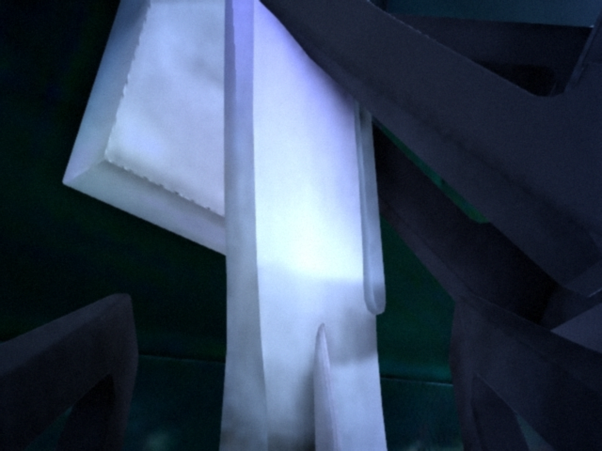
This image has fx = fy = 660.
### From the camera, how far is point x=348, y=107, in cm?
The camera is 10.7 cm from point x=348, y=107.

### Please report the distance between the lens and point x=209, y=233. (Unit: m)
Around 0.254 m.

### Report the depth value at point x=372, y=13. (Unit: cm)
It's about 9.5 cm away.

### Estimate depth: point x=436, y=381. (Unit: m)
Approximately 0.358 m.

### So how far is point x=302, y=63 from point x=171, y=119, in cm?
That's roughly 13.7 cm.

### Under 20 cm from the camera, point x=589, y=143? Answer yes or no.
yes

